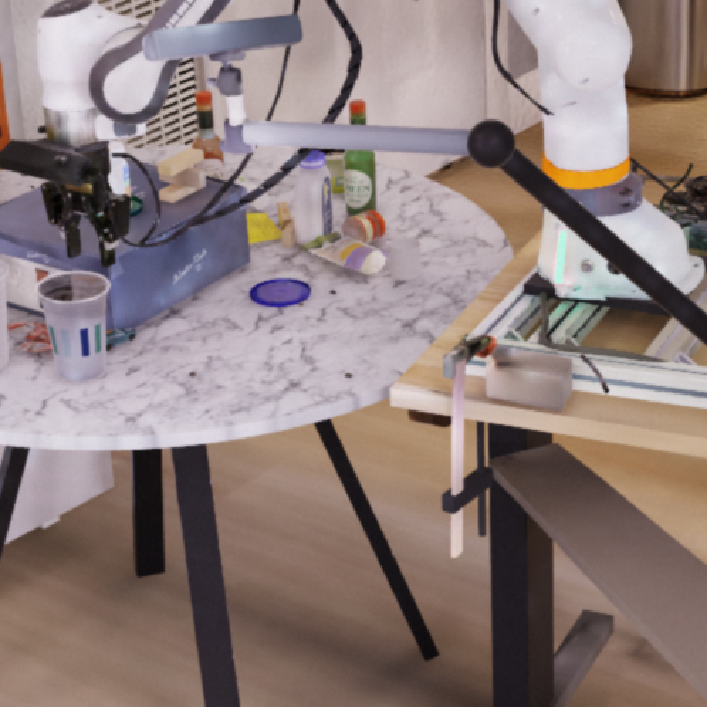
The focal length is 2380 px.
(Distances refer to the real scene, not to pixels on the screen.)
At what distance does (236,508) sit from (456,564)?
0.46 m

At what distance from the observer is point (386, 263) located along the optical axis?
137.92 inches

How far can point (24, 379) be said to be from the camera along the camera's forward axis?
320.0 cm

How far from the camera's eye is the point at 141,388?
3162 mm

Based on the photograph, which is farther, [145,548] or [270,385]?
[145,548]

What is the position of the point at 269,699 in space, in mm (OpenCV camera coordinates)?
(-136, 555, 3814)

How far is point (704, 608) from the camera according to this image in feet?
9.41

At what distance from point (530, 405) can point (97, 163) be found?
0.66m

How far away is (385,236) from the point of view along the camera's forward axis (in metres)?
3.60

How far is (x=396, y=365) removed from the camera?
3.19m

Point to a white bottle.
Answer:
(308, 205)

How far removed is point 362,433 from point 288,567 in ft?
1.69

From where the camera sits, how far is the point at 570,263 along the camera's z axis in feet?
10.27

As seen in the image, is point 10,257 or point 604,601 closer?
point 10,257

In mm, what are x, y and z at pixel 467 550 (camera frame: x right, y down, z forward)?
(202, 348, 4214)

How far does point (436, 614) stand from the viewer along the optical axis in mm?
4026

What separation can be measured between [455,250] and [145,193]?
46.5 cm
